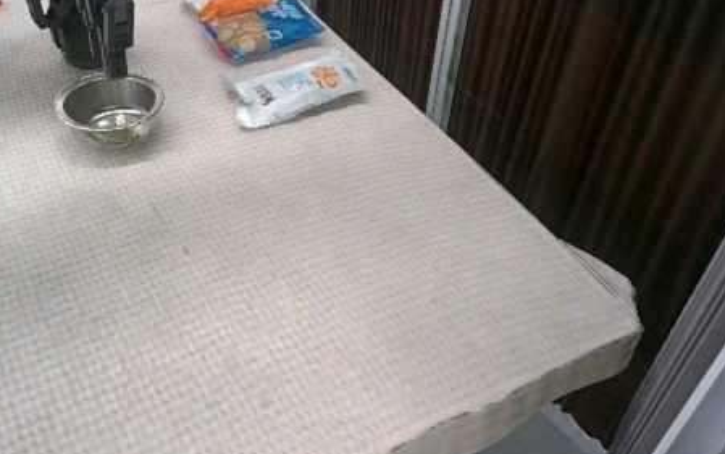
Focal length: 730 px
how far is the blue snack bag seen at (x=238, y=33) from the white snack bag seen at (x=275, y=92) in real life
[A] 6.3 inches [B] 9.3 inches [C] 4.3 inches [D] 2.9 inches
[A] 6.3 inches
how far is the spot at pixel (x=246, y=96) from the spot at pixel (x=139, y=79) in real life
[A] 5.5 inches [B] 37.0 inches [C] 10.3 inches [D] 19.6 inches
[A] 5.5 inches
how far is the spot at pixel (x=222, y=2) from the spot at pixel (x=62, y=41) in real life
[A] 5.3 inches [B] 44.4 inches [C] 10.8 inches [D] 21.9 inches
[C] 10.8 inches
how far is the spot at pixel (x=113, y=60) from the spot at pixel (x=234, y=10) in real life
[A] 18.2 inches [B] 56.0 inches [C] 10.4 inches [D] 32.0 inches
[A] 18.2 inches
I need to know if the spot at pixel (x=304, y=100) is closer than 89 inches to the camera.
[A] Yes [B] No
[A] Yes
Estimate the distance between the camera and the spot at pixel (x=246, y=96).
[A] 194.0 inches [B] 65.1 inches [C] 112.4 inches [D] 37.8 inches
[D] 37.8 inches
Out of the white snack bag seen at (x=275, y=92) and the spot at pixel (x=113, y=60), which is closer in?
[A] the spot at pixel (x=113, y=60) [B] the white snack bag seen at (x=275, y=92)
[A] the spot at pixel (x=113, y=60)
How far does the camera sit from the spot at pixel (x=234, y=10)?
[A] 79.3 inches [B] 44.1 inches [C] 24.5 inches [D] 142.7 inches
[B] 44.1 inches
